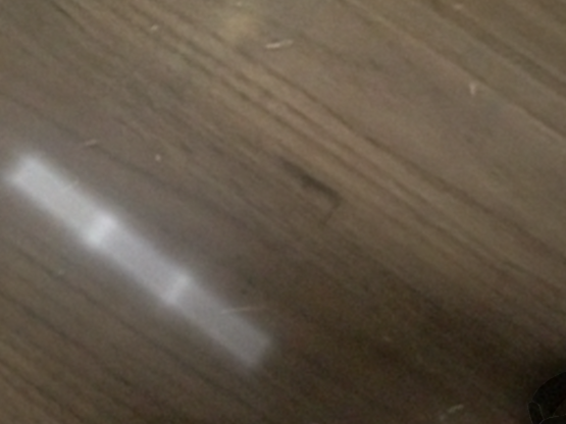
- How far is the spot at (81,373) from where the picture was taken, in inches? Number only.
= 4.8
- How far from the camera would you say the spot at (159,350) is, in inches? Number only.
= 4.9
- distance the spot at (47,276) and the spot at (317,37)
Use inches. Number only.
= 4.7
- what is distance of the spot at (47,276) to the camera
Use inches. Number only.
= 4.9
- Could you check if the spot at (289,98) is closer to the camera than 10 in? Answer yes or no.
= Yes.
